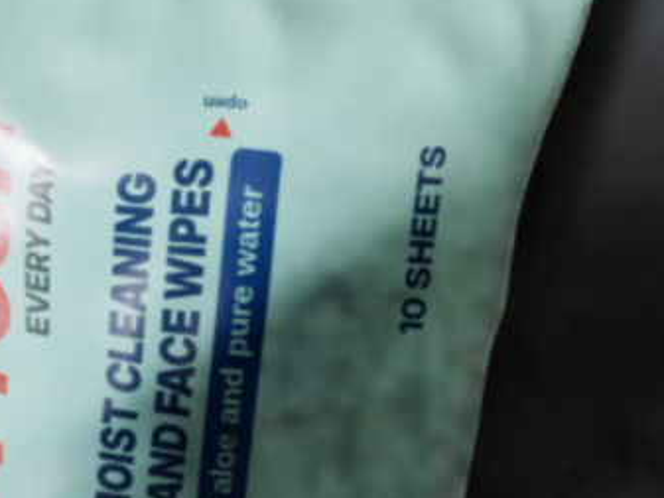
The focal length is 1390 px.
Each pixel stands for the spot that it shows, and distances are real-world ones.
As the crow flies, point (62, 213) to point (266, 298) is 2.1 centimetres.
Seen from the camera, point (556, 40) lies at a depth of 13.5 centimetres.
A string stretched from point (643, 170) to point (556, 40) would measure 2.9 centimetres.
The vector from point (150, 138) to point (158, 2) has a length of 1.3 centimetres.
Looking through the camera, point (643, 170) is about 15.9 centimetres away.
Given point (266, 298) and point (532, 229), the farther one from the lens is point (532, 229).
